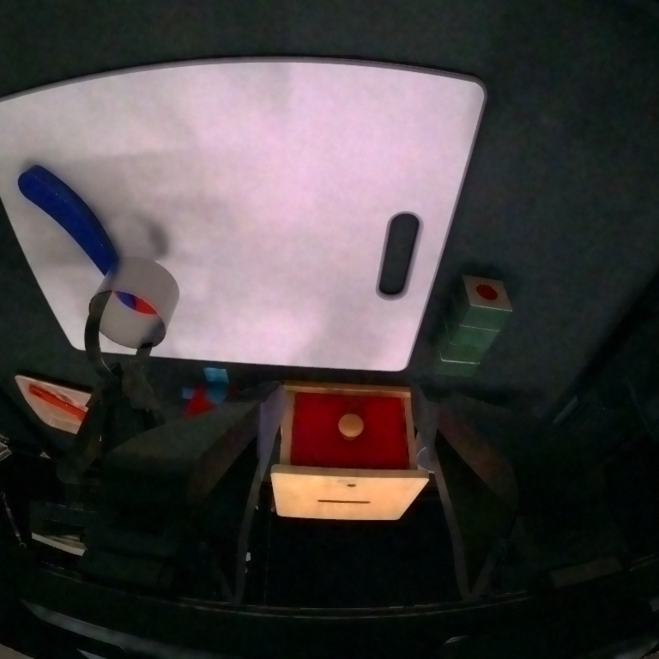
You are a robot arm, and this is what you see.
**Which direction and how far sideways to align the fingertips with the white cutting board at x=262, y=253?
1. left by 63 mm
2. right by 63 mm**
1.

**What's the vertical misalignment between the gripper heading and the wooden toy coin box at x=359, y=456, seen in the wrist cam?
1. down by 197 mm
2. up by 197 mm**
1.

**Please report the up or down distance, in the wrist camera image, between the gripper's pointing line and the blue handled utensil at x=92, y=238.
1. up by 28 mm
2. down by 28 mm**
1.

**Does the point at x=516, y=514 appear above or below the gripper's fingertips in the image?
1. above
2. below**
2.

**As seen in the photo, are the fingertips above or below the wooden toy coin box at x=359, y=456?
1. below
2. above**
2.

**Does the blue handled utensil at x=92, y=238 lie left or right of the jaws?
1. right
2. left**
2.

